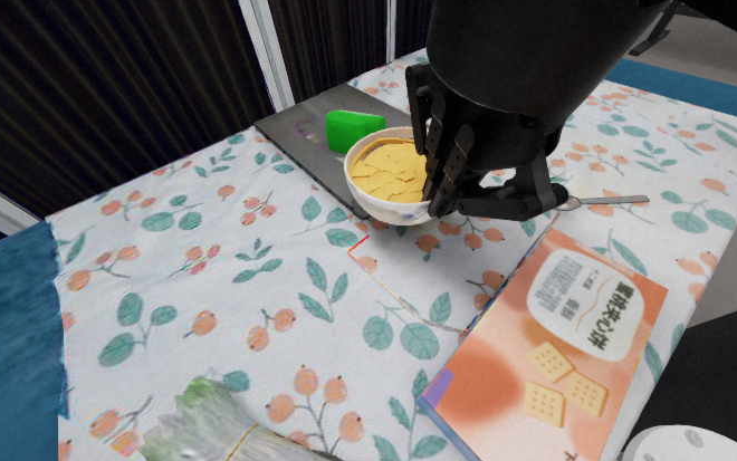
What's the camera depth reading for the bowl at <409, 215>, in cm? Just the number.
23.1
how far behind the spot at <449, 296>, depth-wise, is the spoon at <575, 201>, in cm? Just the number.
6.5
Say whether the spot at <610, 169> is located less than 30 cm from the camera that shot this.
No
how much further back is the spot at <145, 351> compared to the spot at <475, 193>
[cm] Just the number.
7.7
How much farther away does the spot at <162, 192> sit than the spot at <650, 221>, in cm? Just the number.
7.1
What's the distance from my viewpoint to the spot at <472, 9>, in cm? Just the number.
8.6
Tell me how far it is between the spoon at <575, 201> and the bowl at <409, 215>. [cm] Just the number.
25.1
